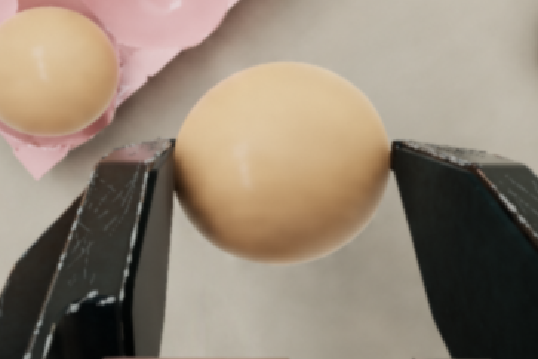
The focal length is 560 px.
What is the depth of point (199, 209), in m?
0.094
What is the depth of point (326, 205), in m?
0.092
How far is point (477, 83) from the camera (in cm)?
20.2
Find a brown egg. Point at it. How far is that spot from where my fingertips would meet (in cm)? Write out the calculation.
Where the fingertips would meet: at (283, 151), depth ≈ 10.7 cm
Brown egg: at (300, 160), depth ≈ 9.0 cm
Ahead = object depth − fingertip depth = 9.0 − 10.7 = -1.7 cm
Right of the fingertips ≈ 0.0 cm
Down from the fingertips ≈ 0.0 cm
Total distance = √(ahead² + right² + down²) = √((-1.7)² + 0.0² + 0.0²) = 1.7 cm
